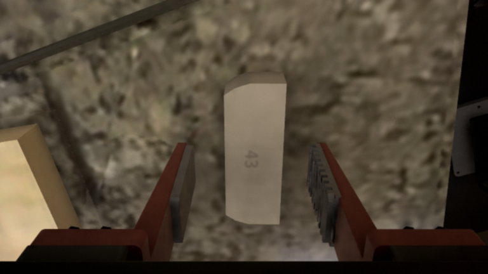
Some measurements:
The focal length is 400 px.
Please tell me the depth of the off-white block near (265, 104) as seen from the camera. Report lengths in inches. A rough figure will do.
6 in.
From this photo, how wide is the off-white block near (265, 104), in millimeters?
24 mm.
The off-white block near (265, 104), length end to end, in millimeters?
69 mm.
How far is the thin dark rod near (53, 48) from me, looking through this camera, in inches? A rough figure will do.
6 in.
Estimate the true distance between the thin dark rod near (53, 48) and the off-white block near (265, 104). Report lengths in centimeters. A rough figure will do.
9 cm.
